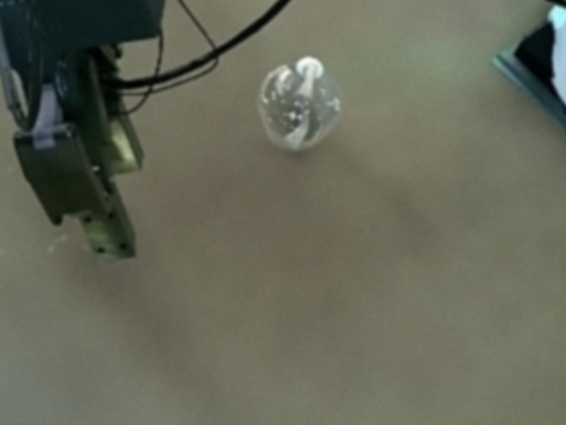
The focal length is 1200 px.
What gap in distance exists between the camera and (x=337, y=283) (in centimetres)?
103.1

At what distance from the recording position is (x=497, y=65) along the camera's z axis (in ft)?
3.784

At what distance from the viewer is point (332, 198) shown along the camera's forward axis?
106.6cm

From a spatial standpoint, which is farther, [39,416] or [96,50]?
[39,416]

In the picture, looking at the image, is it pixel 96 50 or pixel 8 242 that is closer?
pixel 96 50

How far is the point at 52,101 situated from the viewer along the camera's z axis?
0.550 m

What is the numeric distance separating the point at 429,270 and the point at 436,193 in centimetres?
7.7

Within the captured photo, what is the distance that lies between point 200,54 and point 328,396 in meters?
0.343

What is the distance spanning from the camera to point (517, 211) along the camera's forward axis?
108.7 centimetres

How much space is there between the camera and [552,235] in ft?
3.545

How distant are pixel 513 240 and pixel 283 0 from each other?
1.825 ft

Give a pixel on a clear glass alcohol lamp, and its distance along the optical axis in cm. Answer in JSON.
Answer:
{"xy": [295, 112], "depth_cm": 102.5}

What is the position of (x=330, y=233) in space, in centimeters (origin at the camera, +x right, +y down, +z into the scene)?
(4.2, 1.8, 105.1)

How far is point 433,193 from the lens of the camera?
1083mm

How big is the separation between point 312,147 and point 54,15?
0.580 m

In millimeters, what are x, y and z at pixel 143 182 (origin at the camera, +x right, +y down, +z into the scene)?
(-121, -27, 1047)

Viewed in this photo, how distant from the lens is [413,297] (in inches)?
40.74
